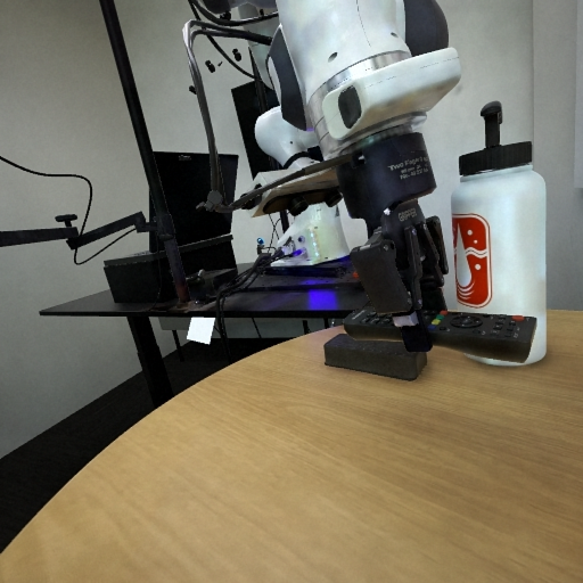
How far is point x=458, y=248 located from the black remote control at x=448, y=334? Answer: about 15.8 cm
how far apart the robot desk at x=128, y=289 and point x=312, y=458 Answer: about 88.8 cm
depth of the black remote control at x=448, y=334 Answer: about 27.2 cm
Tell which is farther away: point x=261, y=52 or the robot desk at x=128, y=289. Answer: the robot desk at x=128, y=289
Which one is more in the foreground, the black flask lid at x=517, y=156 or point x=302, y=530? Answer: point x=302, y=530
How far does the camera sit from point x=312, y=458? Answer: about 29.5 cm
